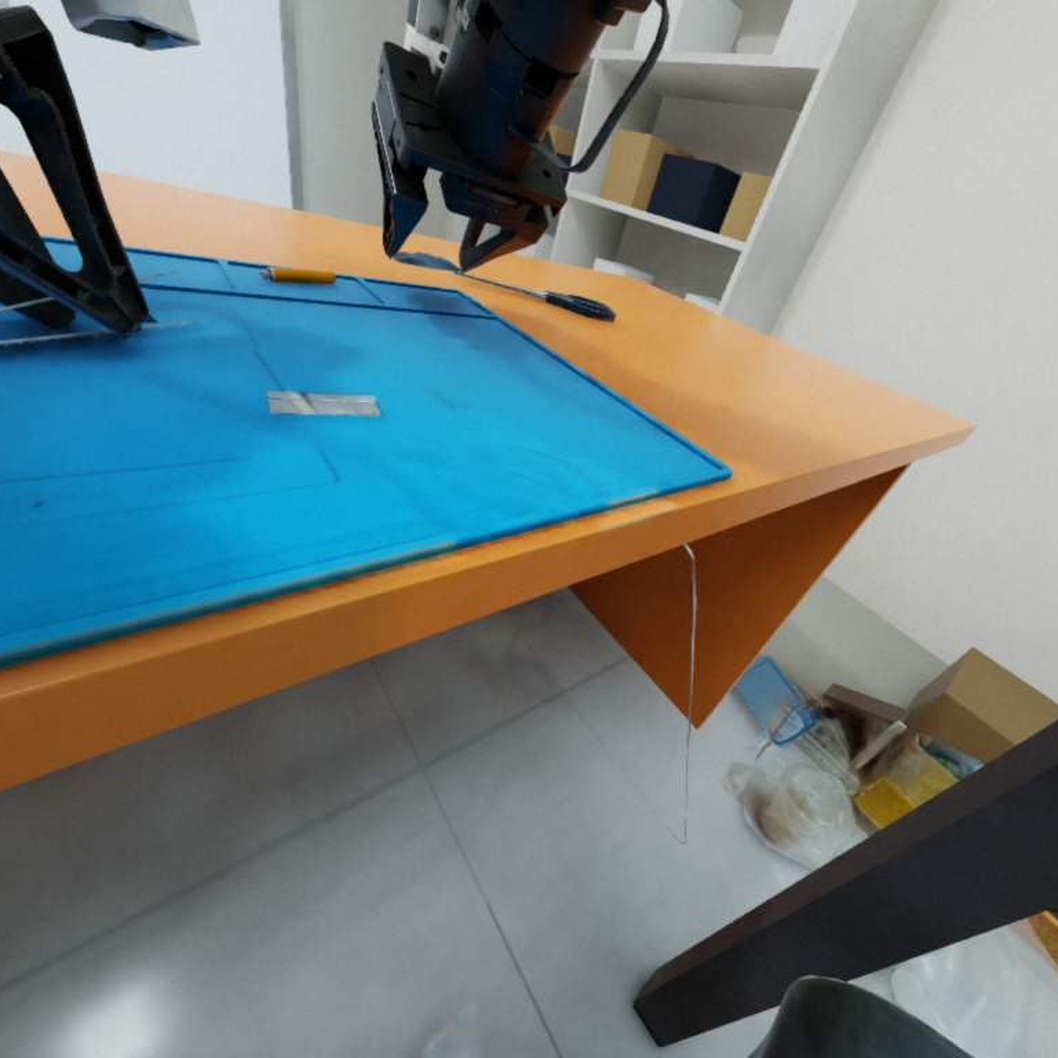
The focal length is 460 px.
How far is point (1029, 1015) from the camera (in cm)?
53.0
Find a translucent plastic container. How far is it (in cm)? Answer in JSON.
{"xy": [810, 816], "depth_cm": 74.8}
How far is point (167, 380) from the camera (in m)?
0.167
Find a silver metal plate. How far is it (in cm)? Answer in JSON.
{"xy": [285, 401], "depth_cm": 17.4}
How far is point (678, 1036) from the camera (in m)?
0.537
